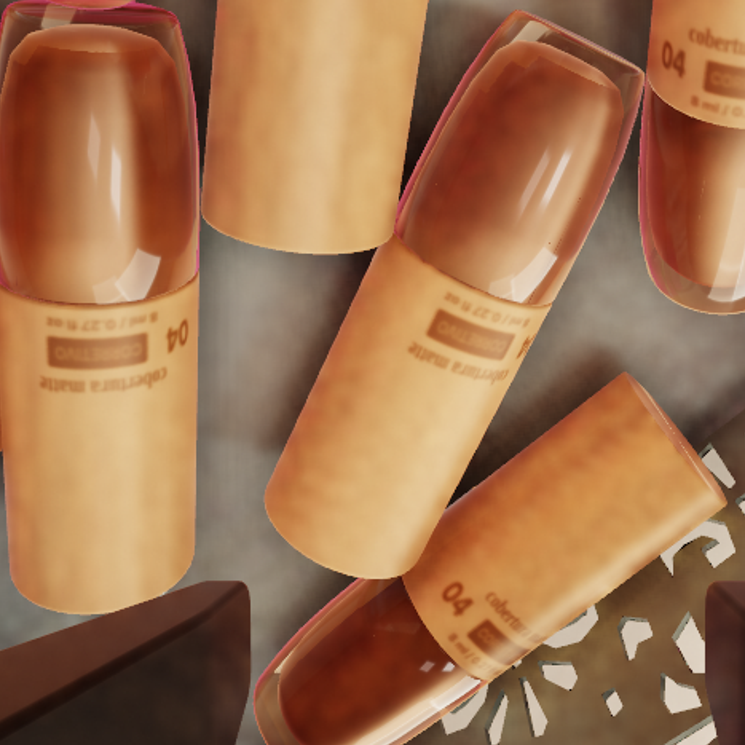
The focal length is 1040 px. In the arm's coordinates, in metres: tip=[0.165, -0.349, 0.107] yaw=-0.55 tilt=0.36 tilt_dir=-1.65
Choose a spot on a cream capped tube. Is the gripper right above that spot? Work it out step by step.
Cream capped tube: pixel (367, 683)
Where the gripper would land: (415, 364)
Offset right in the image ~ -0.009 m
Offset up in the image ~ -0.058 m
Image right, in the arm's axes = (cos(yaw), sin(yaw)) = (cos(-0.55), sin(-0.55)) = (0.853, -0.523)
Image up, in the arm's axes = (-sin(yaw), cos(yaw)) = (0.523, 0.853)
Move = offset right * image right + offset up * image up = -0.009 * (0.853, -0.523) + (-0.058) * (0.523, 0.853) = (-0.038, -0.045) m
Goal = tip + move = (0.165, -0.349) + (-0.038, -0.045) = (0.127, -0.394) m
Distance to move = sqrt((-0.038)**2 + (-0.045)**2) = 0.059 m
Lined up (within 0.02 m)? 0.059 >= 0.02, so no
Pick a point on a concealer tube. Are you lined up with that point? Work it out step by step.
Concealer tube: pixel (493, 161)
Where the gripper would land: (415, 364)
Offset right in the image ~ 0.011 m
Offset up in the image ~ 0.029 m
Image right, in the arm's axes = (cos(yaw), sin(yaw)) = (cos(-0.55), sin(-0.55)) = (0.853, -0.523)
Image up, in the arm's axes = (-sin(yaw), cos(yaw)) = (0.523, 0.853)
Move = offset right * image right + offset up * image up = 0.011 * (0.853, -0.523) + 0.029 * (0.523, 0.853) = (0.025, 0.019) m
Goal = tip + move = (0.165, -0.349) + (0.025, 0.019) = (0.190, -0.330) m
Distance to move = sqrt(0.025**2 + 0.019**2) = 0.031 m
Lined up (within 0.02 m)? 0.031 >= 0.02, so no
